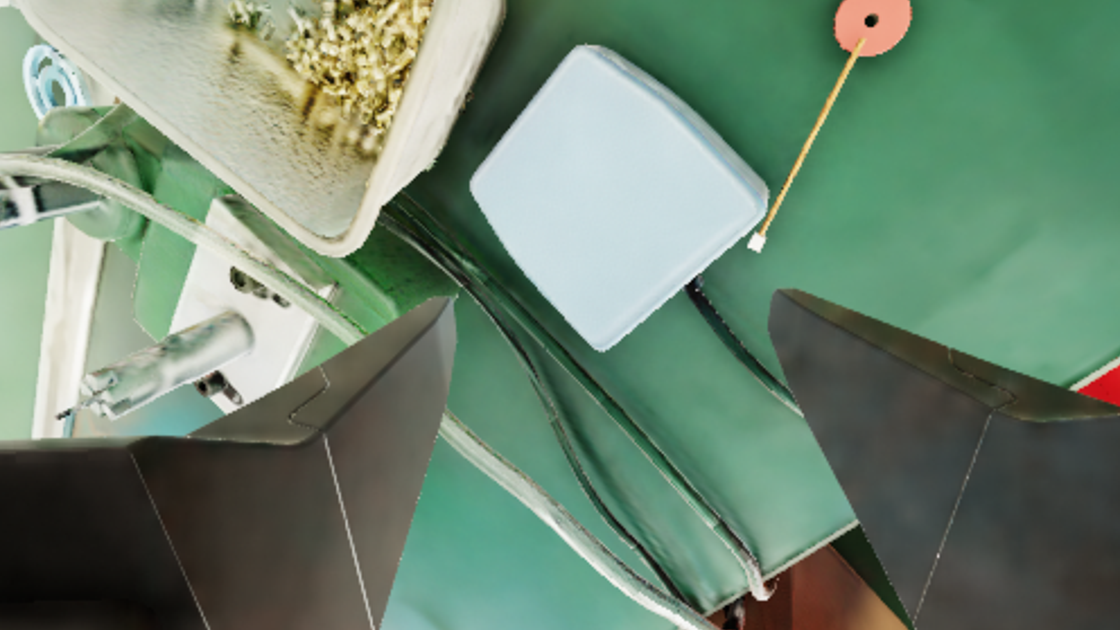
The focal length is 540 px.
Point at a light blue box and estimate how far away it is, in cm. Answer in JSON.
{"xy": [563, 188], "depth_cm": 18.6}
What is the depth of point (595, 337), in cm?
19.7
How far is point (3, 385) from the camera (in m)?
0.472
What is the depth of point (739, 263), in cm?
20.0
